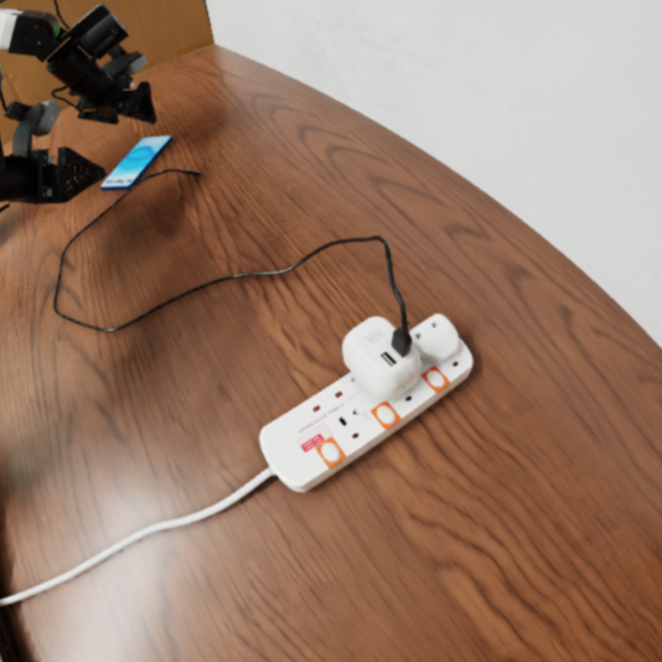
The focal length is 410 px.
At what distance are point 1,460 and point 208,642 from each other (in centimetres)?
30.9

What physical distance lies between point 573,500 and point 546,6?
46.9cm

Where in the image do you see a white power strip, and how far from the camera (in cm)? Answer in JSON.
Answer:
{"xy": [320, 451], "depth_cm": 31.9}

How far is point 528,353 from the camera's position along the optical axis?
0.381m

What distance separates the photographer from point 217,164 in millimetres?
604

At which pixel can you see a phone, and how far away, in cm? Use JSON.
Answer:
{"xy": [132, 160], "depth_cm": 63.4}

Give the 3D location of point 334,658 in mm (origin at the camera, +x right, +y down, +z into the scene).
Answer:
(6, 252, 246)

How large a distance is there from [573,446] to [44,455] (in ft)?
1.737

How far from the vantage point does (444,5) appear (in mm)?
381

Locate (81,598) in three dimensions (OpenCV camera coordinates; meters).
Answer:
(-0.223, 0.245, 0.269)

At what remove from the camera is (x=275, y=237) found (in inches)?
19.47

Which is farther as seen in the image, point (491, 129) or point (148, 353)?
point (491, 129)

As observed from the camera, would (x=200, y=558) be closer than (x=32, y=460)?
Yes

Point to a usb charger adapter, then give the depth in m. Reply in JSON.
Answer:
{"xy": [365, 346], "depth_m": 0.323}

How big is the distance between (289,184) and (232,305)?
219mm

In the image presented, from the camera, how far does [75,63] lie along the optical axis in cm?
42.0

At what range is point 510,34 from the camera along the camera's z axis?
0.339 meters

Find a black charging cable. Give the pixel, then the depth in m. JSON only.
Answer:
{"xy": [384, 242], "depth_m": 0.299}

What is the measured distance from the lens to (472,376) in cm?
37.4

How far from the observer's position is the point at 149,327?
1.417 feet
